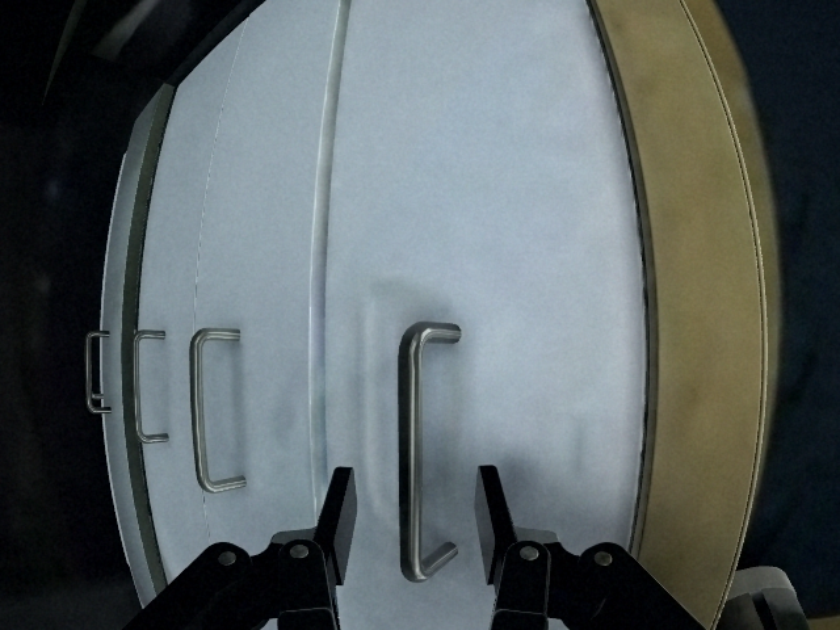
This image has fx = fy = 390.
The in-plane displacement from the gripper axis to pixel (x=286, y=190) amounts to 3.1 in left and 4.3 in up.
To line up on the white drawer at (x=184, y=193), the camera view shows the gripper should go up.
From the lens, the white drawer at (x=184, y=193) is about 12.6 in away.
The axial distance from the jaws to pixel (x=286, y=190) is 4.8 in.
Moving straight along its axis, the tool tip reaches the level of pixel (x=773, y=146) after 1.5 in.
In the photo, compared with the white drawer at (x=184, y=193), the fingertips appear lower.
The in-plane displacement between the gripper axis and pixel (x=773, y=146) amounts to 7.2 in right and 5.6 in up.
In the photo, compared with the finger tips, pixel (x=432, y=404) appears higher.
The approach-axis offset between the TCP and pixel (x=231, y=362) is 4.5 in.
